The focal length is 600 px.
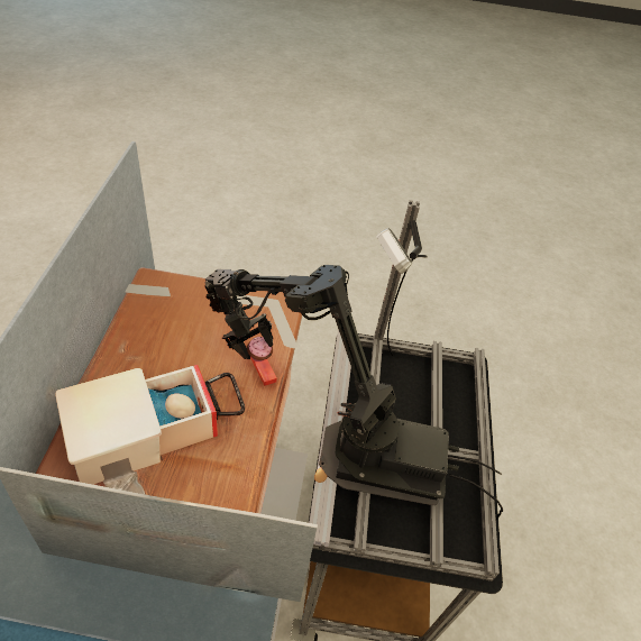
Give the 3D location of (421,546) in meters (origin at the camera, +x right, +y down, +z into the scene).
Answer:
(0.182, 0.406, 1.081)

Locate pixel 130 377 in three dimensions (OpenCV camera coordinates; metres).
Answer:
(-0.347, 0.105, 1.085)

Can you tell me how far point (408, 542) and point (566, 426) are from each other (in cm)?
119.1

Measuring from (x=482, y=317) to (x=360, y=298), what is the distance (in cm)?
48.1

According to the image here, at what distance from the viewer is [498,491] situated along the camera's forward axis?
6.136ft

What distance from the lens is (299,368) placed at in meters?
2.105

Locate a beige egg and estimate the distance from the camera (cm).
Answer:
(182, 406), 108.8 cm

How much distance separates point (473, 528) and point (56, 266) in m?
0.882

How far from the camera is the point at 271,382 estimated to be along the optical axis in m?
1.227

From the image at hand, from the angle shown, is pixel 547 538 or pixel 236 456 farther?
pixel 547 538

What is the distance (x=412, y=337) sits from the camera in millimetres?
2255

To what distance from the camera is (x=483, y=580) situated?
105.1 cm

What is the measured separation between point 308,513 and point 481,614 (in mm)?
538

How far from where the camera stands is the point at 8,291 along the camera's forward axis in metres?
2.208

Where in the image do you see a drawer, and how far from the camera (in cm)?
(181,436), 108.5 cm

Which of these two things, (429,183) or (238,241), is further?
(429,183)

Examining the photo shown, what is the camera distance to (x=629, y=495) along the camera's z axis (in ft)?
6.253

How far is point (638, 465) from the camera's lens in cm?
198.3

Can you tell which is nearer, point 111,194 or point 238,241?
point 111,194
